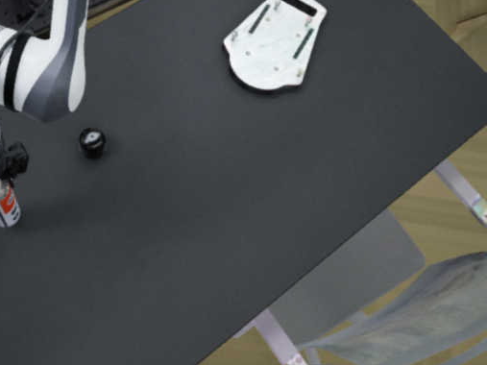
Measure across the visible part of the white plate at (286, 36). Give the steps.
Real span ≈ 17.0 cm
Edge pixels: (236, 27), (310, 53)
Span in the image = √((310 − 236)² + (53 − 27)²) = 78 px
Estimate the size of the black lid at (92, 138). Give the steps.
Real span ≈ 6.4 cm
Edge pixels: (92, 127), (92, 159)
Span in the image = 159 − 127 = 32 px
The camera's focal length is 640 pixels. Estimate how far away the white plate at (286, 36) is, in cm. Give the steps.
Distance from the camera = focal length × real span ÷ span in the image = 640 × 17.0 ÷ 78 = 139.5 cm
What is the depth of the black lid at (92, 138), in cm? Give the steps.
Distance from the camera = focal length × real span ÷ span in the image = 640 × 6.4 ÷ 32 = 128.0 cm
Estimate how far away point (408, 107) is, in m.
1.394
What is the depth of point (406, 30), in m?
1.469
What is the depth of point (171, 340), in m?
1.152
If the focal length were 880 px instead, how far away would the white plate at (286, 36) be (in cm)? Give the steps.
Distance from the camera = focal length × real span ÷ span in the image = 880 × 17.0 ÷ 78 = 191.8 cm
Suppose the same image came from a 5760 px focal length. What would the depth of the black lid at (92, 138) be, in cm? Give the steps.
Distance from the camera = focal length × real span ÷ span in the image = 5760 × 6.4 ÷ 32 = 1152.0 cm
